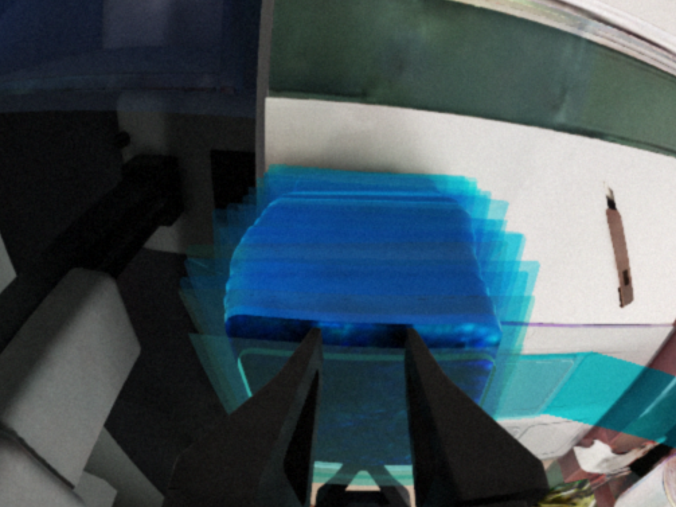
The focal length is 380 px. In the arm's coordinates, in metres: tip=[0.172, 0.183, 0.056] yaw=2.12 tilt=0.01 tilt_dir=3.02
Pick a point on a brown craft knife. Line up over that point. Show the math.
Brown craft knife: pixel (628, 297)
Going straight down, the gripper lands at: (363, 320)
Error right in the picture ≈ 0.273 m
Error up in the picture ≈ -0.130 m, after correcting for the viewing angle (in raw pixels, the point is above the landing spot)
Picture right, in the arm's axes = (cos(yaw), sin(yaw)) = (cos(2.12), sin(2.12)) = (-0.522, 0.853)
Picture up, in the arm's axes = (-sin(yaw), cos(yaw)) = (-0.853, -0.522)
Move = error right × picture right + error up × picture up = 0.273 × (-0.522, 0.853) + (-0.130) × (-0.853, -0.522) = (-0.032, 0.301) m
Goal = tip + move = (0.172, 0.183) + (-0.032, 0.301) = (0.140, 0.484) m
Length of the move = √((-0.032)² + 0.301²) = 0.303 m
Lined up before moving (within 0.02 m)? 0.303 ≥ 0.02, so no
